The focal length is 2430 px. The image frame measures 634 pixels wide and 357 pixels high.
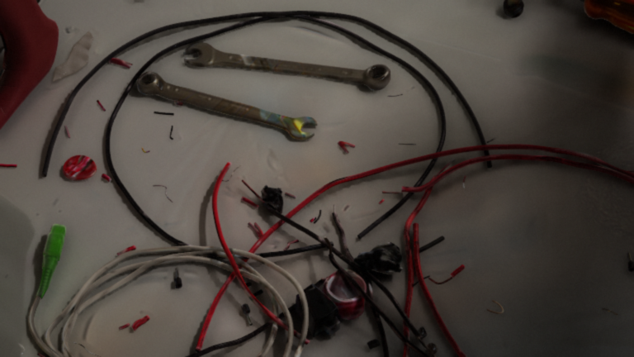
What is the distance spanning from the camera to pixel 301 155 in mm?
1567

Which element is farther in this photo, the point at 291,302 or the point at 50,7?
the point at 50,7

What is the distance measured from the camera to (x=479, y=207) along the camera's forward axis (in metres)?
1.534

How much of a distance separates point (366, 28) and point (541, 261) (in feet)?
0.796

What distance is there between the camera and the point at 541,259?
1501 mm

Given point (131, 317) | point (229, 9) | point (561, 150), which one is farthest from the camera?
point (229, 9)

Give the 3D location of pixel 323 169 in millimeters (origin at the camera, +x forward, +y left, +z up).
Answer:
(1558, -4, 6)

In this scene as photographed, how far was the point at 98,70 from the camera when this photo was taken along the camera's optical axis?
5.334 feet

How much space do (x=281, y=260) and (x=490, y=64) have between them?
228 millimetres

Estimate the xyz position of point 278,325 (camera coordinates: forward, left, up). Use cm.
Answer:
(146.3, 2.3, -8.8)

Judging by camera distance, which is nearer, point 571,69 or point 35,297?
point 35,297

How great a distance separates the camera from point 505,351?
144.7cm

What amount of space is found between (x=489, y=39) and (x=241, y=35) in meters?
0.169

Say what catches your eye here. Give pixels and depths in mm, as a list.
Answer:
- black coiled wire (442, 72): 1618 mm
- red wire (494, 157): 1555 mm
- white fibre cable coil (53, 259): 1490 mm
- looped black wire (440, 104): 1596 mm
- steel wrench (280, 122): 1583 mm

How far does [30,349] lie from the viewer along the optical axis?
1.449m

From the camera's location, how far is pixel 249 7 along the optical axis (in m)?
1.672

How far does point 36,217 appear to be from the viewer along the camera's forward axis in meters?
1.528

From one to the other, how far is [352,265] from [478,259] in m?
0.079
